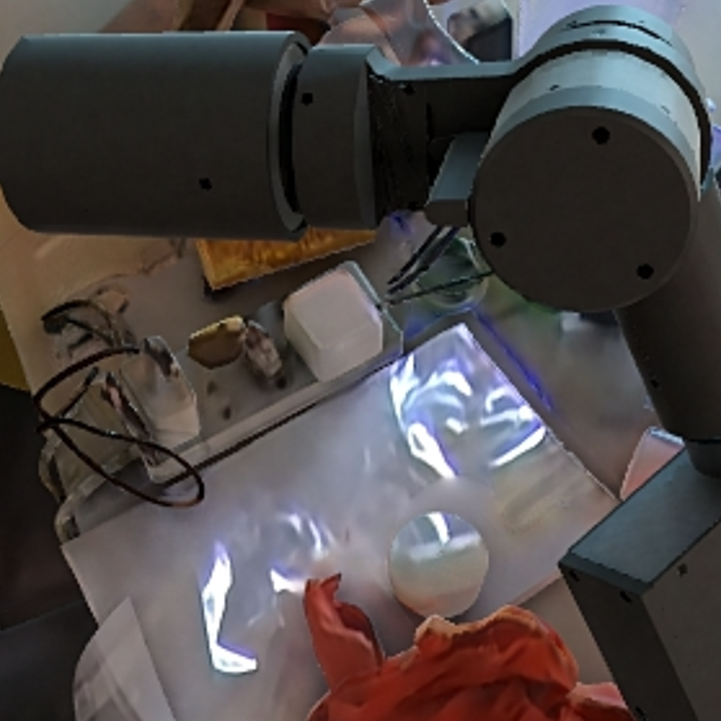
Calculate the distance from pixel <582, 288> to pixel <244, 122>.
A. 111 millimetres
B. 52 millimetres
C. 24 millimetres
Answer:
A
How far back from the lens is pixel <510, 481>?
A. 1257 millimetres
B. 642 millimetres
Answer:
B
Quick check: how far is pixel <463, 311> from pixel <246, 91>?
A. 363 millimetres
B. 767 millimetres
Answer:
A
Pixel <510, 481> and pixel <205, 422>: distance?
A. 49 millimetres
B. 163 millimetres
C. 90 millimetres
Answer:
B
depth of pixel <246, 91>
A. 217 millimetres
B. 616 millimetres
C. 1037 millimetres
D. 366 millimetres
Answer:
D
